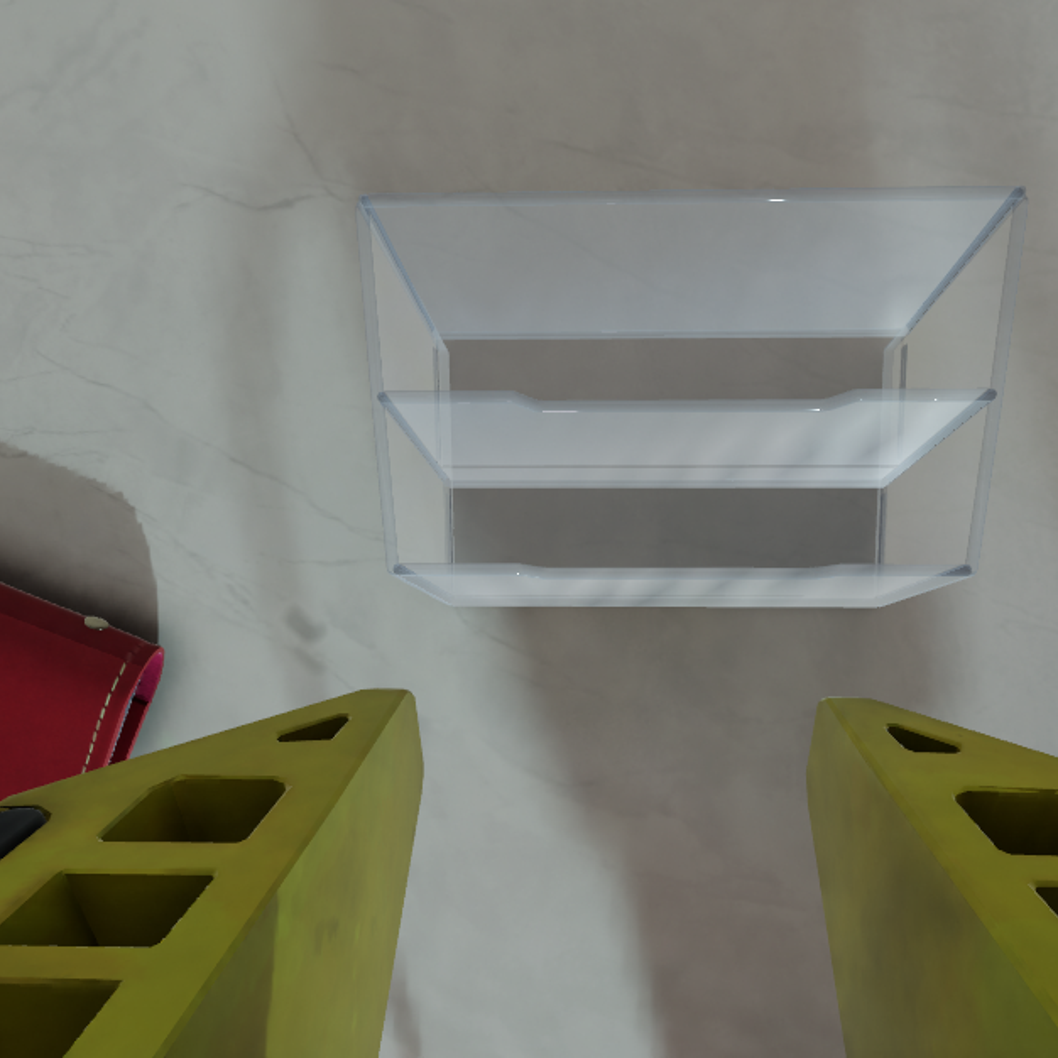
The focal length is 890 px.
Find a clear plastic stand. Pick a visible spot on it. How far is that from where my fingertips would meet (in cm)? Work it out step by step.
Where the fingertips would meet: at (610, 731), depth ~ 9.5 cm
Clear plastic stand: at (702, 384), depth ~ 18.8 cm
Ahead = object depth - fingertip depth = 18.8 - 9.5 = 9.3 cm
Right of the fingertips ~ 2.2 cm
Down from the fingertips ~ -5.1 cm
Straight-line distance = sqrt(ahead**2 + right**2 + down**2) = sqrt(9.3**2 + 2.2**2 + (-5.1)**2) = 10.8 cm
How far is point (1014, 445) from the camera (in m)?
0.203
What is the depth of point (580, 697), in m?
0.215
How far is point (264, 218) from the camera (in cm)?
20.1
